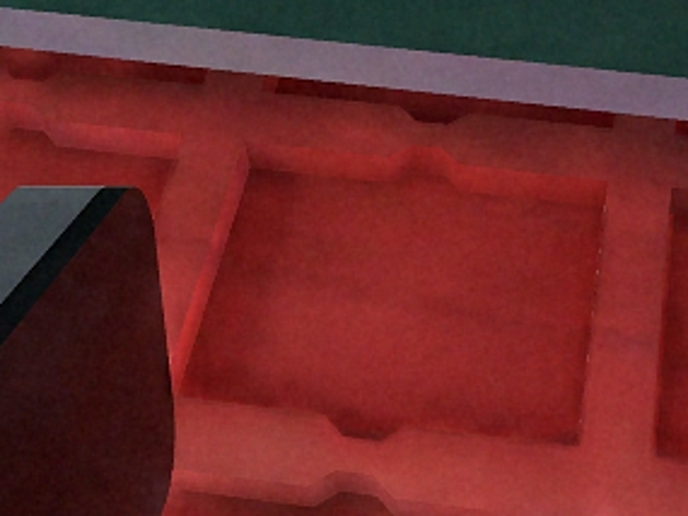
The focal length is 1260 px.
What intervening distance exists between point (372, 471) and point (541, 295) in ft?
0.209

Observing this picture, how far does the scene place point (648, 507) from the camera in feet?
0.823

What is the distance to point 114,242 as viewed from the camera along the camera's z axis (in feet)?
0.239

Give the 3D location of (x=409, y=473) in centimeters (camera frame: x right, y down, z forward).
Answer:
(1.4, 4.5, 26.1)

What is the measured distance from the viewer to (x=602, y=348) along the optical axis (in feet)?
0.898

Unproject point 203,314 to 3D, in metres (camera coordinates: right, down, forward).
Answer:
(-0.033, 0.013, 0.302)

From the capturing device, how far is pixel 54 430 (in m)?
0.063

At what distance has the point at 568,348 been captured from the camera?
11.28 inches

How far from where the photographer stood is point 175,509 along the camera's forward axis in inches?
10.76

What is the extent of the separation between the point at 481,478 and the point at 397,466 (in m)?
0.018

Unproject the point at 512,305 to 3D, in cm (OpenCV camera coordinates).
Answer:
(4.0, 1.1, 29.5)

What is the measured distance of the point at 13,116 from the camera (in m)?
0.338

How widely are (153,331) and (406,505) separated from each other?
0.187m

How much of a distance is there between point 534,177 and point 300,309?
66mm

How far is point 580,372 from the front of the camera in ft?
0.927

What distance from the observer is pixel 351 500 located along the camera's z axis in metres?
0.270
